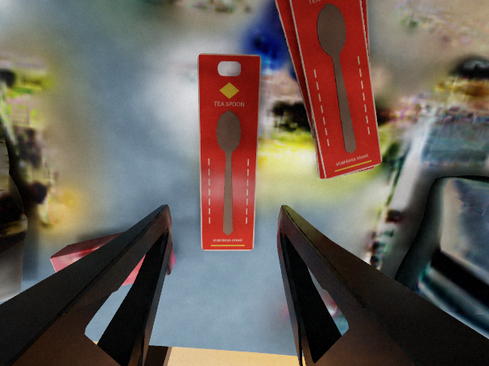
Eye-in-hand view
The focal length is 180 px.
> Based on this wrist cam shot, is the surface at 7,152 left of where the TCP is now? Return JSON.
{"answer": true}
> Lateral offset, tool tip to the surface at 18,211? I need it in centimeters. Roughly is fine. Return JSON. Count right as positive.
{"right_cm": -15}
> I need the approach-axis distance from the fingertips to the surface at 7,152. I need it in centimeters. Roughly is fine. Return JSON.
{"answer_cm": 5}
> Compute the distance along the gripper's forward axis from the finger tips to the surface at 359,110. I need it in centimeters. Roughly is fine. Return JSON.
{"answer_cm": 6}
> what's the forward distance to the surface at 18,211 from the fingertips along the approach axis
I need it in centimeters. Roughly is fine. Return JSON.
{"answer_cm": 3}
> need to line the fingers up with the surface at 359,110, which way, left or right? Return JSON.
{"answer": "right"}
